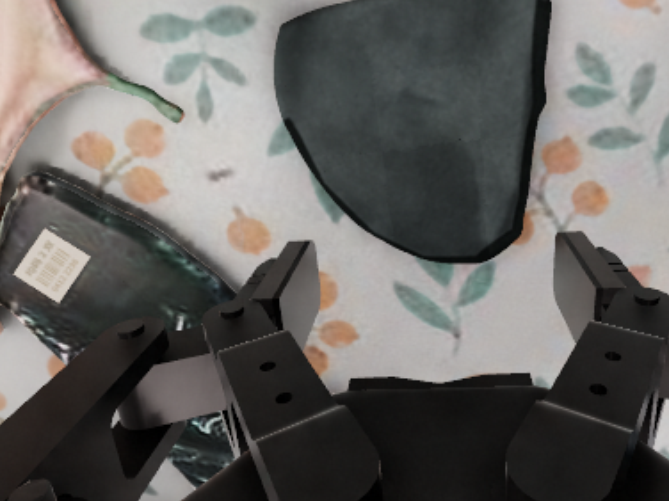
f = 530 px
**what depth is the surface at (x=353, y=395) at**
8.8 centimetres

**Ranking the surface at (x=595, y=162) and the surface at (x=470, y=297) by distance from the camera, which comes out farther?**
The surface at (x=470, y=297)

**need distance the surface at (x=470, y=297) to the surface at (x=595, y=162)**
10.2 centimetres

